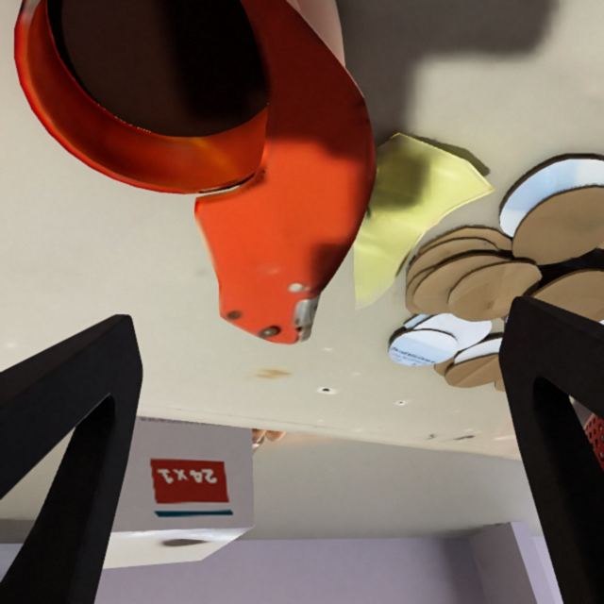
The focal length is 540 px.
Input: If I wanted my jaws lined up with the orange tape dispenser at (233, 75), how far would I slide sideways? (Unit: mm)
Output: left: 25
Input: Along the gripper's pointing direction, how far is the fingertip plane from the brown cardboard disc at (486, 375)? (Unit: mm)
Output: 227
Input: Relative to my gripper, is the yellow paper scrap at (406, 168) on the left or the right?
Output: right
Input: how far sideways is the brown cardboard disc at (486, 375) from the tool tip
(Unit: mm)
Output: right: 136
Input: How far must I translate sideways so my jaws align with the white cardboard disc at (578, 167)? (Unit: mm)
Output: right: 122
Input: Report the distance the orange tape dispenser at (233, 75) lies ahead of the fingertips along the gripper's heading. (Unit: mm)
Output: 100
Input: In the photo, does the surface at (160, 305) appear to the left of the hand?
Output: yes
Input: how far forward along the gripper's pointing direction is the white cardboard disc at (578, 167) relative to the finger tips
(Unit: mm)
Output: 160
